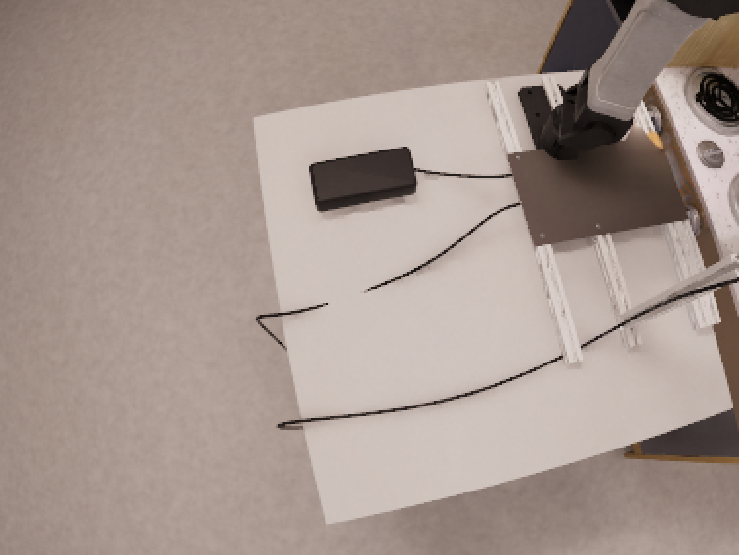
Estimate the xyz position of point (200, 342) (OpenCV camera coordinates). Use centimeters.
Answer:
(-41.4, 15.4, 132.8)

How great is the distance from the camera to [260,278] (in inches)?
53.86

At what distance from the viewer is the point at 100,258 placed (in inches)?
54.86

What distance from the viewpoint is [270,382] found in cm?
129.9

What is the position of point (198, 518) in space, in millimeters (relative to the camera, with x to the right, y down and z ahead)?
(-421, 559, 1213)

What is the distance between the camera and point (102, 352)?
1.326 metres

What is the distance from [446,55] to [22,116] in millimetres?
1339

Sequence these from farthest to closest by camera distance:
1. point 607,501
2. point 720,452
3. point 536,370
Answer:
1. point 607,501
2. point 720,452
3. point 536,370

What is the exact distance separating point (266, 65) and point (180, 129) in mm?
305

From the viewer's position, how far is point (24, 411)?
128.7 centimetres

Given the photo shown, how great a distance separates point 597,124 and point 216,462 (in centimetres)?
109.1

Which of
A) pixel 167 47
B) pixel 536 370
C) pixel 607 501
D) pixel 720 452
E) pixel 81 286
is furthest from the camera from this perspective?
pixel 167 47

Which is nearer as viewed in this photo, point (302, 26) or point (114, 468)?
point (114, 468)

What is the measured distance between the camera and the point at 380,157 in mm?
697

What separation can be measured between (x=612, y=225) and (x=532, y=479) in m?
0.771

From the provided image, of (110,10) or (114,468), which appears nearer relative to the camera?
(114,468)

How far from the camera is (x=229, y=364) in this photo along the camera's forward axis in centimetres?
131.2

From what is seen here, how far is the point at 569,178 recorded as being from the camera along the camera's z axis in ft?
2.291

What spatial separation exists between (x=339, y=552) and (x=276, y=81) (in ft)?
4.077

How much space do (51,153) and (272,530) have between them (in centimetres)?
123.0

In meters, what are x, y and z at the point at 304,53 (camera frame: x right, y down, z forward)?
(-0.203, -0.649, 1.551)

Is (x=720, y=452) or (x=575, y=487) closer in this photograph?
(x=720, y=452)

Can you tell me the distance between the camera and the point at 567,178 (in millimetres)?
698
